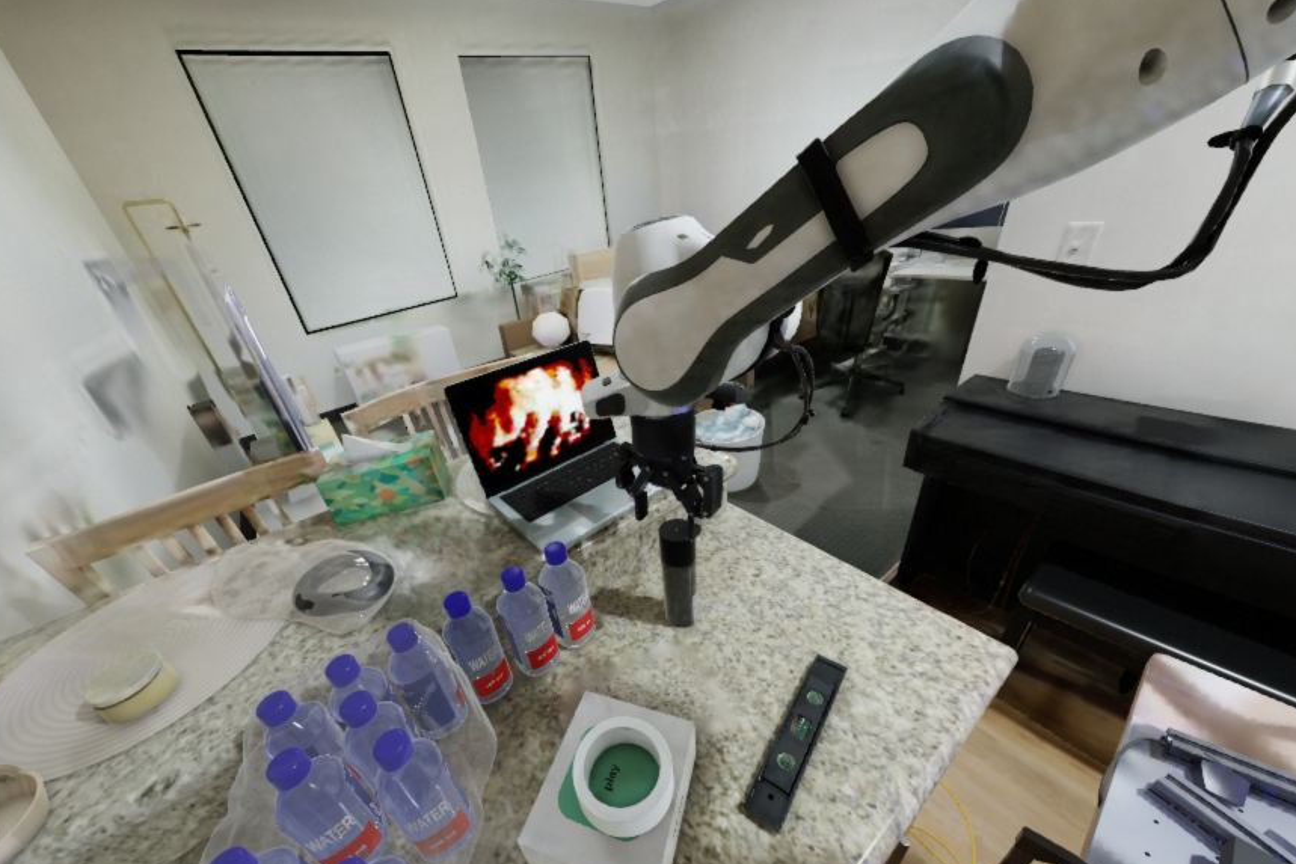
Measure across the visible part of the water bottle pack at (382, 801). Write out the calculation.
True size: about 23.7 cm
Endpoints: (237, 774), (482, 821)
Apparent size = sqrt((482 - 237)^2 + (821 - 774)^2) = 249 px
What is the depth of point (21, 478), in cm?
104.3
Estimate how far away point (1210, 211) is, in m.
0.23
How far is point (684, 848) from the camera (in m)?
0.47
